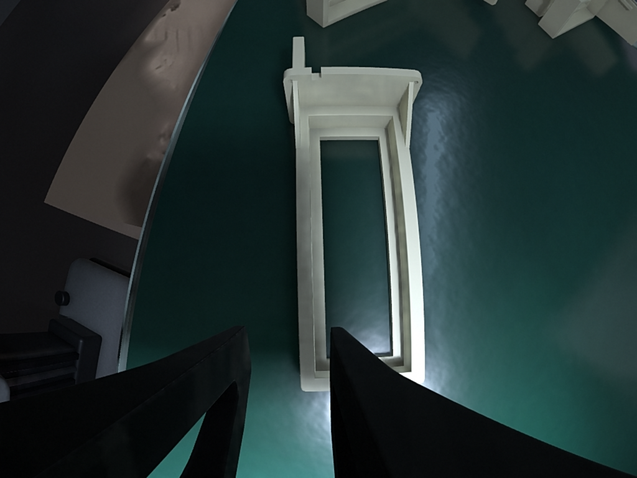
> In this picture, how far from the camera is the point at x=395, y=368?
0.130 m
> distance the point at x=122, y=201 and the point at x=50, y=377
0.422 m
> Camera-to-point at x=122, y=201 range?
0.449 m
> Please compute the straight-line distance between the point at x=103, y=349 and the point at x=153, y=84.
0.619 m
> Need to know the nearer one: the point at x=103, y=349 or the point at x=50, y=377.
The point at x=50, y=377
